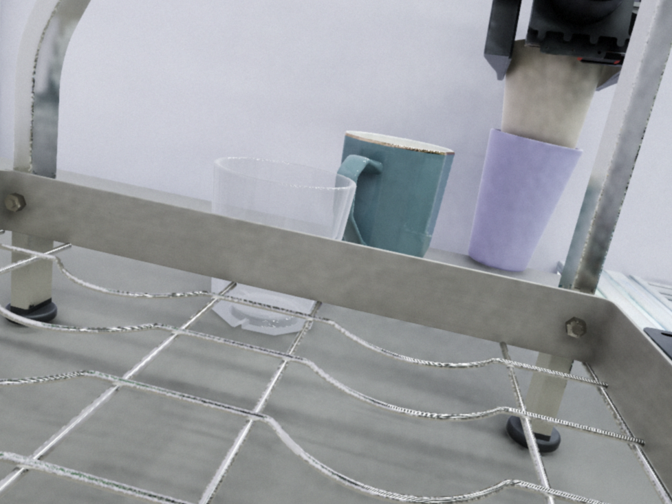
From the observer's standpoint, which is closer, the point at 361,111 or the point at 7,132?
the point at 361,111

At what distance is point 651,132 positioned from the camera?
0.590 m

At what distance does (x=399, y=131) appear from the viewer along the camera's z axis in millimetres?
632

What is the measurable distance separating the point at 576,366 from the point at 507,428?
119mm

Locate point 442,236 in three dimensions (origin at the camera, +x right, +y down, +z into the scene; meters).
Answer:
(0.126, -0.019, 0.653)

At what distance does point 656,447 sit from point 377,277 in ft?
0.387

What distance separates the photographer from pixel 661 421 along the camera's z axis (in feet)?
0.554

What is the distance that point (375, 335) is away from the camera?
0.344 m

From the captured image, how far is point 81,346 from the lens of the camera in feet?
0.882

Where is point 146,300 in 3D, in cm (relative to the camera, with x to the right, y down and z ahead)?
(-11.5, 3.0, 33.3)

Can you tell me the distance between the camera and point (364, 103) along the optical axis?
24.84 inches

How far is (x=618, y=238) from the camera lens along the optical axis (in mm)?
621

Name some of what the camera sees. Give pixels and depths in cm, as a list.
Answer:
- purple cup [523, 202]: 51.6 cm
- silver metal dish rack [629, 384]: 19.5 cm

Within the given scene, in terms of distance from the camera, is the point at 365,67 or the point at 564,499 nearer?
the point at 564,499

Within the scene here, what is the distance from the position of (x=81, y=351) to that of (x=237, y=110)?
44.7cm

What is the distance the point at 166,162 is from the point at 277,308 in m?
0.515

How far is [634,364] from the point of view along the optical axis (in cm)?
19.4

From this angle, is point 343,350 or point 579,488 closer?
point 579,488
